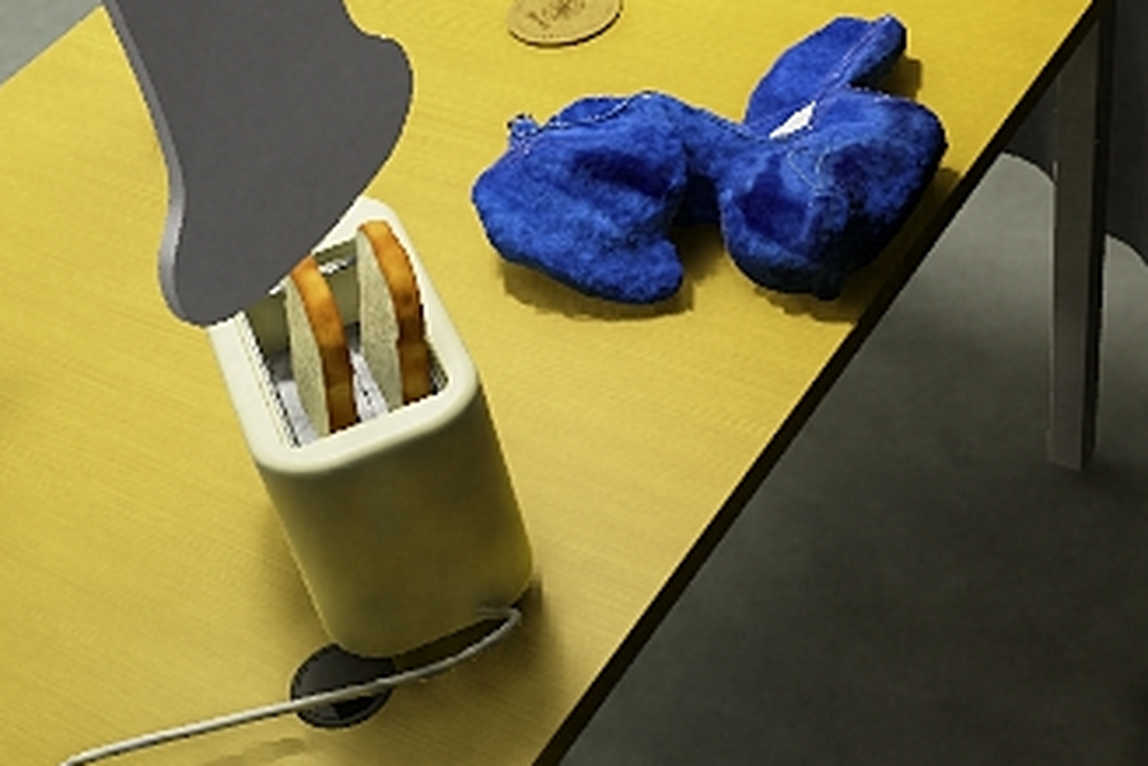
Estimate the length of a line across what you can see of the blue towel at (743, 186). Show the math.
Actual span ~ 30.6 cm
Edge pixels: (506, 258), (943, 126)
Apparent span = sqrt((943 - 506)**2 + (258 - 126)**2) = 457 px
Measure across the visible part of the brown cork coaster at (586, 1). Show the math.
Actual span ~ 9.3 cm
Edge pixels: (507, 12), (618, 12)
Apparent span = 618 - 507 = 111 px
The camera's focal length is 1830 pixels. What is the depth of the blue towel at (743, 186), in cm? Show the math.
Distance = focal length * actual span / apparent span = 1830 * 30.6 / 457 = 122.5 cm
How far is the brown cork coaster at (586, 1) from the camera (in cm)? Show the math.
Distance = focal length * actual span / apparent span = 1830 * 9.3 / 111 = 153.3 cm
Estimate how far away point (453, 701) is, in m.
1.02
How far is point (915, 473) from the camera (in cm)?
207.2
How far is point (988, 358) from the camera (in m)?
2.18
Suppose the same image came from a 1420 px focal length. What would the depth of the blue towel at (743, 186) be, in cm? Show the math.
Distance = focal length * actual span / apparent span = 1420 * 30.6 / 457 = 95.1 cm
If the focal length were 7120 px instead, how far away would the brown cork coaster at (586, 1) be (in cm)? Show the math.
Distance = focal length * actual span / apparent span = 7120 * 9.3 / 111 = 596.5 cm
